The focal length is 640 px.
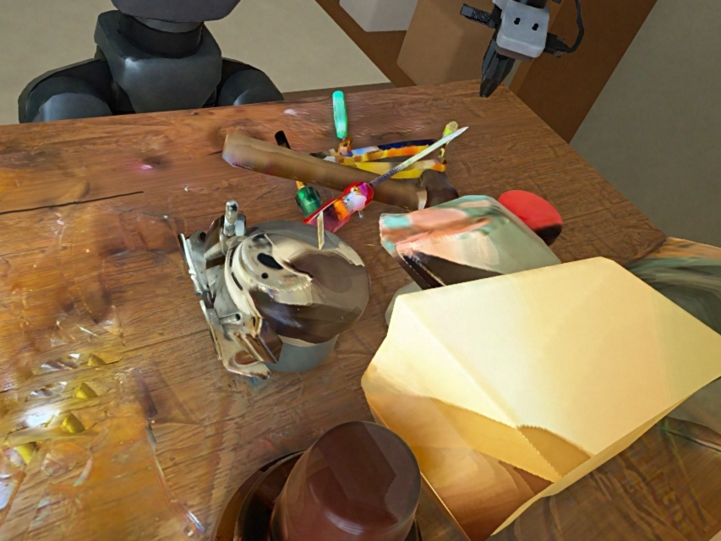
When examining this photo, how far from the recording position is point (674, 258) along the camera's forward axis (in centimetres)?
60.8

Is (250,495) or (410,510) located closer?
(410,510)

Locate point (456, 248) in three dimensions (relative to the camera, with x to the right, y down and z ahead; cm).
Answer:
(7.5, -1.7, 49.5)

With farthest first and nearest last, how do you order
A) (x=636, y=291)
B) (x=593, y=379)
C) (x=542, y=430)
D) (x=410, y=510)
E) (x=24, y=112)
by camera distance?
1. (x=24, y=112)
2. (x=636, y=291)
3. (x=593, y=379)
4. (x=542, y=430)
5. (x=410, y=510)

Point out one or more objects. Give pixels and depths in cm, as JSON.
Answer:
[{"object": "green screwdriver", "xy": [339, 104], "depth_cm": 76.4}, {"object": "yellow container", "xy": [499, 422], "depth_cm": 36.9}, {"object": "multicolored screwdriver", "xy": [340, 215], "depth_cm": 58.4}, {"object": "brown sledge hammer", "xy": [316, 172], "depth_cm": 61.8}]

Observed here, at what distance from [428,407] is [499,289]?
8.5 cm

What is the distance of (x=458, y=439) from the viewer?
1.319 ft

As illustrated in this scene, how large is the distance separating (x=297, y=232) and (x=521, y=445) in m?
0.237

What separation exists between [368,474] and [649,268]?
15.26 inches

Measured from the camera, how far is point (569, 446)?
373 millimetres

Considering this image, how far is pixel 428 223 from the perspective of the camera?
51.5cm

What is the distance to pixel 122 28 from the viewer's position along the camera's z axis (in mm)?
738

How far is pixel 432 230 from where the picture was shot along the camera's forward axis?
504 millimetres

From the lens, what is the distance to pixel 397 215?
535mm

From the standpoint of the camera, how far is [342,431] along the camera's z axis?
1.115ft

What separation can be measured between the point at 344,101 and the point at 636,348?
481 millimetres

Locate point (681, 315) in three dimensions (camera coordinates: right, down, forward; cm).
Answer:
(22.6, 3.2, 44.7)

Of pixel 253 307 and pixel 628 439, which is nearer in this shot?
pixel 253 307
